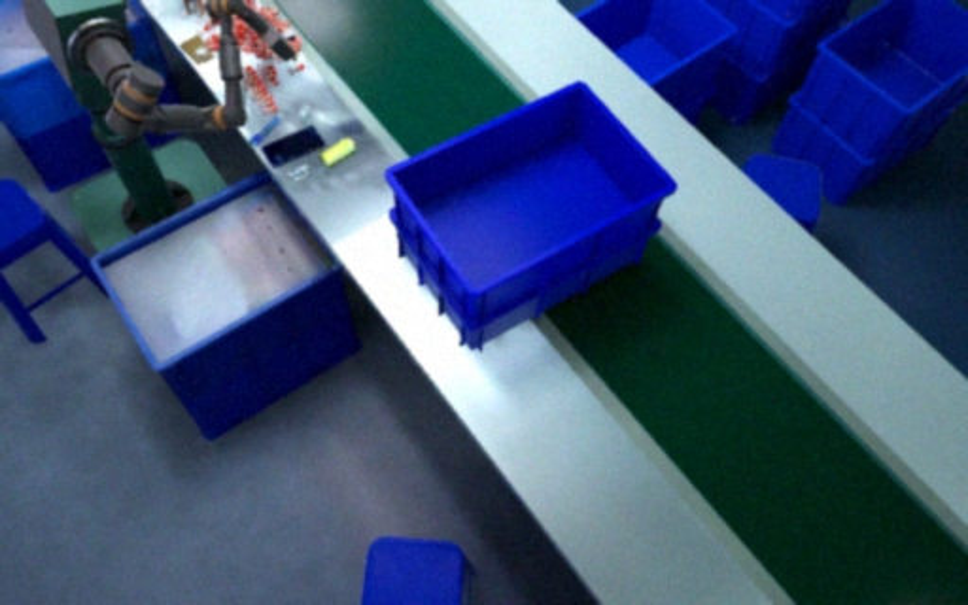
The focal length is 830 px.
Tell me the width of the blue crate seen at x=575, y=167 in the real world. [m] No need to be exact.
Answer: 0.7
